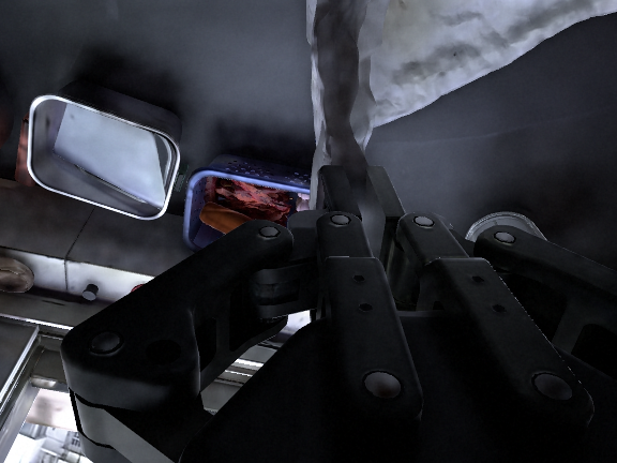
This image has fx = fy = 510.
The picture puts the rectangular metal container at [60, 170] at a depth of 47.2 cm.
The surface at [552, 296] and the rectangular metal container at [60, 170] are 45.9 cm apart.
The picture puts the surface at [552, 296] at a depth of 12.5 cm.
The surface at [98, 57] is more remote from the camera than the surface at [306, 240] by 30.9 cm.
From the lens, the surface at [185, 207] is about 46.9 cm away.
In camera coordinates, the surface at [426, 160] has a depth of 49.7 cm.
